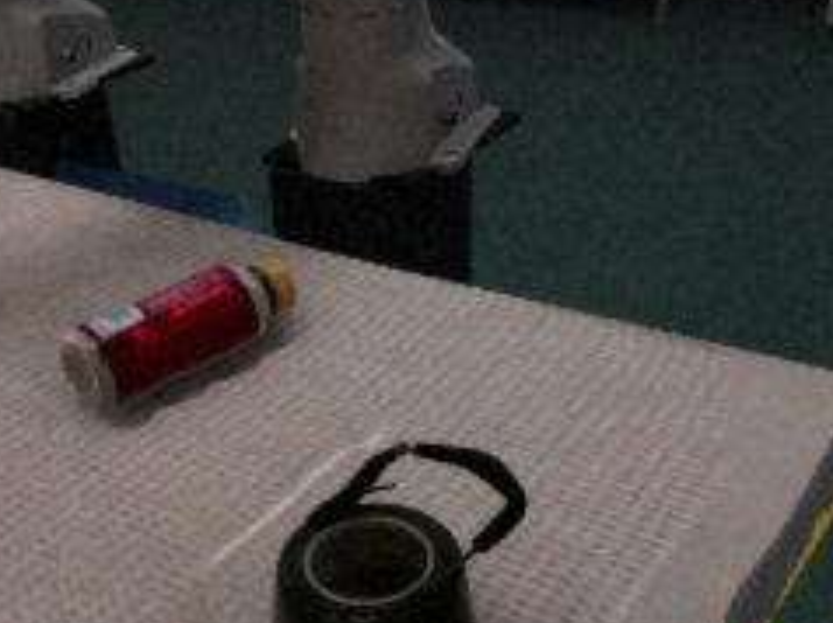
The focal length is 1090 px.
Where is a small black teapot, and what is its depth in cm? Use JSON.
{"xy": [383, 582], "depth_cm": 55.4}
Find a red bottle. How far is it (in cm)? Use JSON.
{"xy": [236, 306], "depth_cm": 72.0}
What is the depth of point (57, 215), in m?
0.973
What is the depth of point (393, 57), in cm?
93.4
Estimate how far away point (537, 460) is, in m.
0.634
